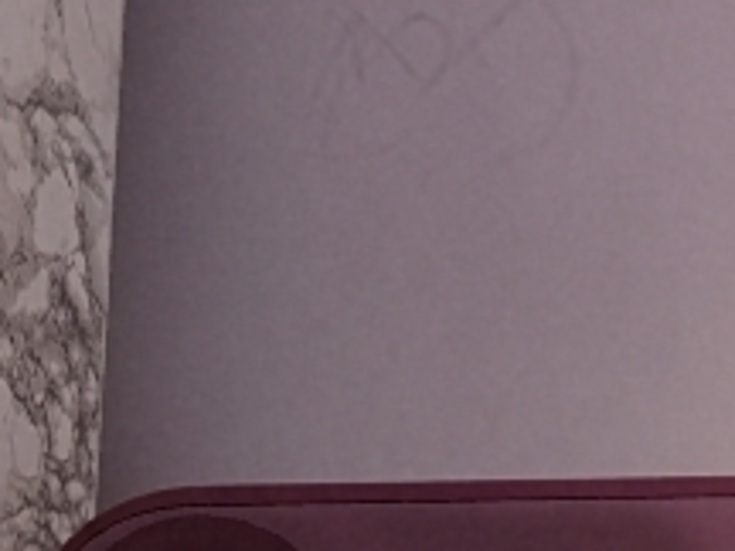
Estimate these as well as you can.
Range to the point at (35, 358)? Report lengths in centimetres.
~54.2 cm
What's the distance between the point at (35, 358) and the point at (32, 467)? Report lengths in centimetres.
~4.5 cm
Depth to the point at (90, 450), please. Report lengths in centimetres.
~61.4 cm
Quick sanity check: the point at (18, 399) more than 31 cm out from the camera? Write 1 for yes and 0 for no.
1
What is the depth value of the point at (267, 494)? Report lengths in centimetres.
~9.2 cm
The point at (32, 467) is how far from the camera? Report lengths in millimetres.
~537 mm
